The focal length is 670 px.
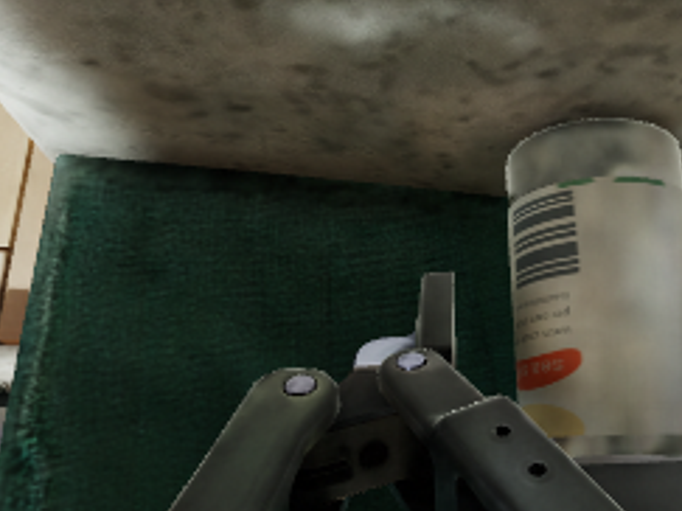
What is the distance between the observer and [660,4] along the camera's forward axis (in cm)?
10.7

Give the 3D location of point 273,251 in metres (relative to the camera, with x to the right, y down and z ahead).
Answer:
(-0.015, -0.001, 0.183)

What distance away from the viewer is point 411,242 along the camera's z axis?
0.187 m

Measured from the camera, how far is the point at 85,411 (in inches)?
6.66

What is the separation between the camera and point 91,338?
17.3 centimetres

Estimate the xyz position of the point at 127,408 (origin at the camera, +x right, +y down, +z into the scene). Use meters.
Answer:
(-0.046, 0.035, 0.170)

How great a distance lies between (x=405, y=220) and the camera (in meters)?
0.189

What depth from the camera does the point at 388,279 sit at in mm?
184

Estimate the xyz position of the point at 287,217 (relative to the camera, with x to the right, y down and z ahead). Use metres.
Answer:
(-0.012, -0.010, 0.186)

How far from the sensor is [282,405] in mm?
111

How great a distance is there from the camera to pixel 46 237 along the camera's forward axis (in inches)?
7.05

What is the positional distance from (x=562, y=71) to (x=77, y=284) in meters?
0.123

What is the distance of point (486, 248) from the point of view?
0.190 m
